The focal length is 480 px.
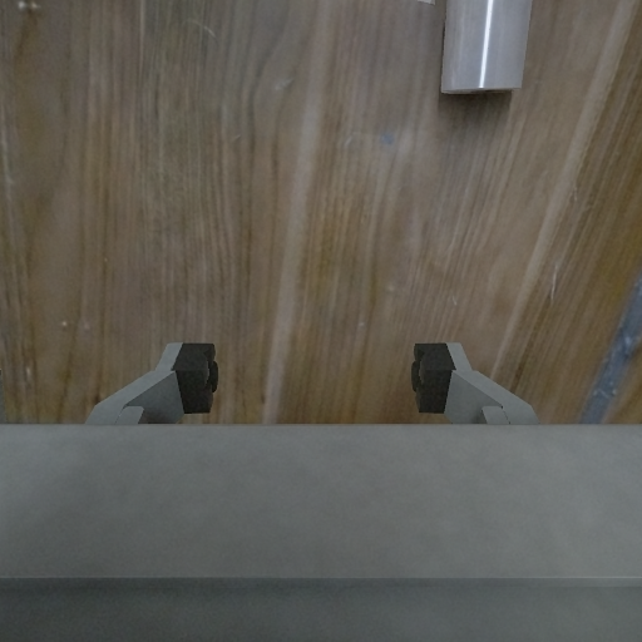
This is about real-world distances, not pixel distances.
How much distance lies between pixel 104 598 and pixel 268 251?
27.8 centimetres

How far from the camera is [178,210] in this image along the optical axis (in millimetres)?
332

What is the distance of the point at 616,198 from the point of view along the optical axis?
0.324 m

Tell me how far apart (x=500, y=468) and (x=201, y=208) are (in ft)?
0.926

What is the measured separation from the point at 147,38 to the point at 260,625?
0.323 m

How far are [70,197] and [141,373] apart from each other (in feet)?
0.462

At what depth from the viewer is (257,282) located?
352mm

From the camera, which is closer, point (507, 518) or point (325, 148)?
point (507, 518)

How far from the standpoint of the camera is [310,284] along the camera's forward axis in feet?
1.153

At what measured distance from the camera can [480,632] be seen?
77mm

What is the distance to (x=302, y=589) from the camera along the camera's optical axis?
0.272 feet

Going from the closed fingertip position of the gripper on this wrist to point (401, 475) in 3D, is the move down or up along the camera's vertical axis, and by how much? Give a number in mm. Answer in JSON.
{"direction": "down", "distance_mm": 20}

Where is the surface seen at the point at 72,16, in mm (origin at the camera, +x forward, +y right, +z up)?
(288, -150, 184)

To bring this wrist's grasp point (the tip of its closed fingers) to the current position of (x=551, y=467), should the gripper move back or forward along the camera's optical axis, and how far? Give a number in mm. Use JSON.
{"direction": "back", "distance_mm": 63}

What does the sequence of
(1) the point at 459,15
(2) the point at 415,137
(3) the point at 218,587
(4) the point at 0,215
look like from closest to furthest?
1. (3) the point at 218,587
2. (1) the point at 459,15
3. (2) the point at 415,137
4. (4) the point at 0,215

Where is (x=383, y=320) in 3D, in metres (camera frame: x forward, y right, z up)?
(0.362, 0.047, 0.000)

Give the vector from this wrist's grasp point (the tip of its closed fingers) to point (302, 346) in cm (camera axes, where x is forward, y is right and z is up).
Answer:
(20.7, -1.2, -0.8)

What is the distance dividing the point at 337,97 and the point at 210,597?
29.3 centimetres

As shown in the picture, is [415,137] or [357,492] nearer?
[357,492]

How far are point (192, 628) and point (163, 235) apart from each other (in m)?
0.298

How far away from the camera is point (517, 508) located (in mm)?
93

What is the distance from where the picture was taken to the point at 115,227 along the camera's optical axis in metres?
0.337

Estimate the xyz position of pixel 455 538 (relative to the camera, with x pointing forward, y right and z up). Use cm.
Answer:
(8.8, 2.5, -4.0)

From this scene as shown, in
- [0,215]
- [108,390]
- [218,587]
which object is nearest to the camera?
[218,587]

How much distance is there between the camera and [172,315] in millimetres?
363

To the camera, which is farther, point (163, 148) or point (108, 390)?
point (108, 390)

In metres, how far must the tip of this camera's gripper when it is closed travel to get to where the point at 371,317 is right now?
0.201
